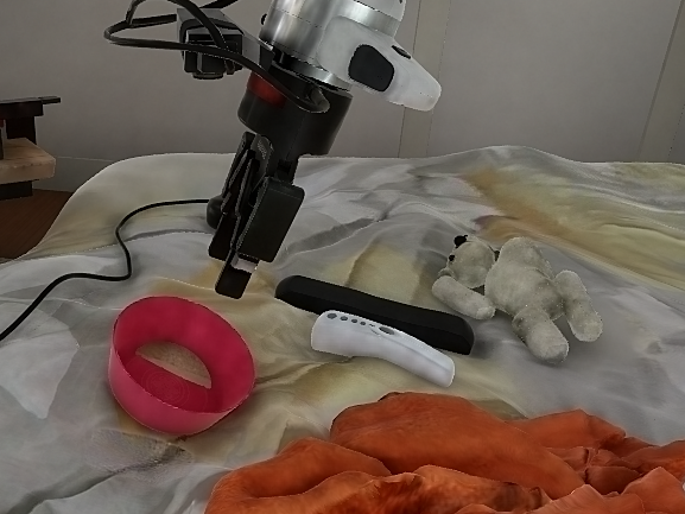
### What's the camera depth reading for pixel (x=38, y=266)? Report lengths in millimeters.
about 729 mm

### What's the camera depth reading for the white teddy bear at (x=508, y=284)? Report lengths in millimeters.
about 821 mm

### What's the camera depth reading for the white remote at (x=412, y=357)? Report lengths in millimeters.
about 655 mm

### What's the camera depth reading for pixel (x=321, y=398)? Report lengths in millimeters.
about 607 mm

### What's the camera depth reading for the black cable at (x=7, y=331)? Report lengths in millimeters.
about 588 mm

### What's the camera depth reading for the pinkish-red bowl at (x=154, y=394)? Report lengths in millimeters.
about 569 mm

